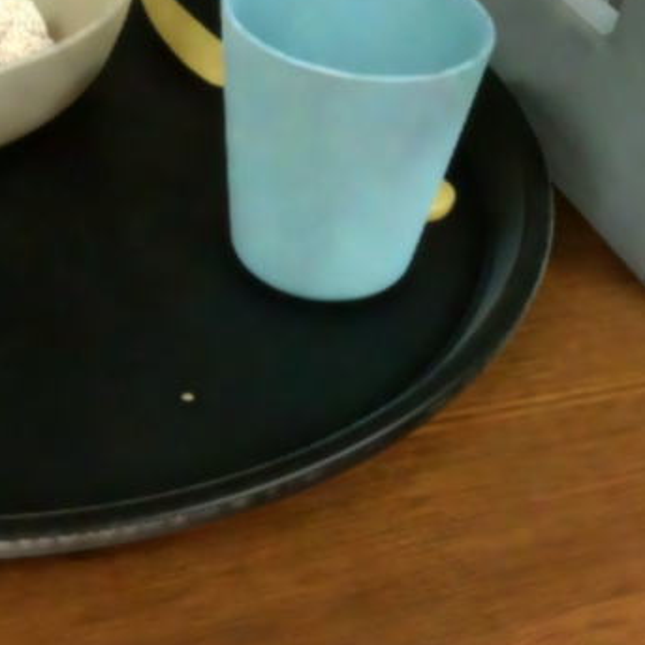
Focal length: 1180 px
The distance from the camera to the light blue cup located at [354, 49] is 36.6 cm.
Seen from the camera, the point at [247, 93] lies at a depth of 31.4 cm.
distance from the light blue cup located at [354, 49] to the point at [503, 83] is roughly 9.1 cm
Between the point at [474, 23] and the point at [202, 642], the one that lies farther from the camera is the point at [474, 23].
